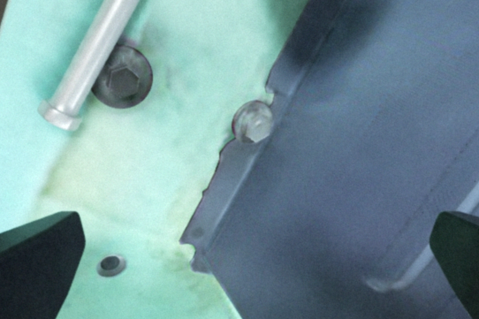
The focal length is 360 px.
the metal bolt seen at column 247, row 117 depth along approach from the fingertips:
13 cm
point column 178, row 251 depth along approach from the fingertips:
13 cm
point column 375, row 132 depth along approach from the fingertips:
9 cm
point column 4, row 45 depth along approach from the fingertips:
9 cm
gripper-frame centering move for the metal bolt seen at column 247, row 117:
1 cm to the right / 2 cm down
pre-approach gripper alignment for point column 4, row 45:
10 cm to the left / 3 cm up
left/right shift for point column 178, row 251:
4 cm to the left
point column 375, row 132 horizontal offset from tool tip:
7 cm to the right
